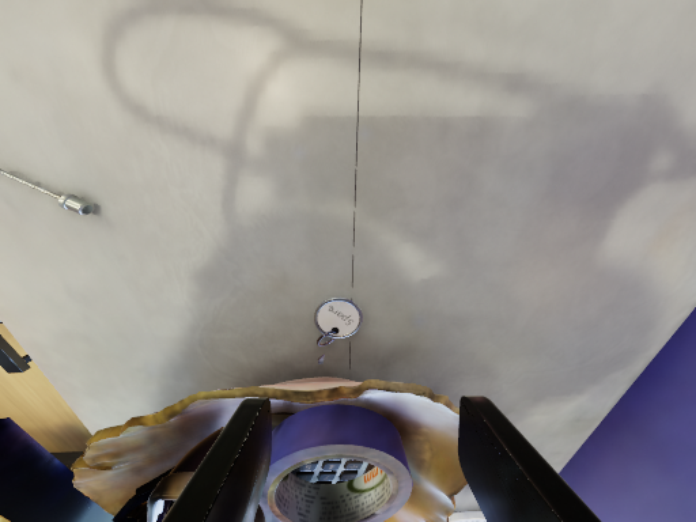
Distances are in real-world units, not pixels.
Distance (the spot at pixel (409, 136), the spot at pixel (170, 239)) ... 13 cm
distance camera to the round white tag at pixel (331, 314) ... 14 cm
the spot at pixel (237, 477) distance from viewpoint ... 4 cm
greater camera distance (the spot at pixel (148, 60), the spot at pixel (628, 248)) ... The spot at pixel (628, 248)
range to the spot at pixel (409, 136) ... 10 cm
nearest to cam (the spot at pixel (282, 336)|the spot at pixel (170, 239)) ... The spot at pixel (170, 239)
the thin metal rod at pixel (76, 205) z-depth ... 10 cm
